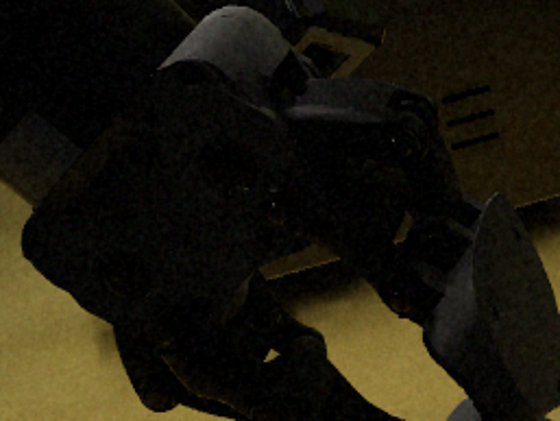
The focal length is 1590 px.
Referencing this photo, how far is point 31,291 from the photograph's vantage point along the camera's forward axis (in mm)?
841

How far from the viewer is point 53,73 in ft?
1.12

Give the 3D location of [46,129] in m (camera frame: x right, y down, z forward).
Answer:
(-0.049, -0.017, 0.344)

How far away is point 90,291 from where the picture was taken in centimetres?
37.1

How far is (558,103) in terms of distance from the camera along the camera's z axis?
0.72 m

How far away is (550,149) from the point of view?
0.73 m

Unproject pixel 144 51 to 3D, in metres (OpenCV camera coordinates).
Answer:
(-0.029, -0.034, 0.347)

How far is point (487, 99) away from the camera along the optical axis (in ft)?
2.35

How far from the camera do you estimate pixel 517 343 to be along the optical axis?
1.151 ft

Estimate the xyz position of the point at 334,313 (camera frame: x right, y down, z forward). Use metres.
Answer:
(0.025, 0.048, 0.740)

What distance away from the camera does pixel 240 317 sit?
386mm

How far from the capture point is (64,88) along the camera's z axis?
34.1 centimetres
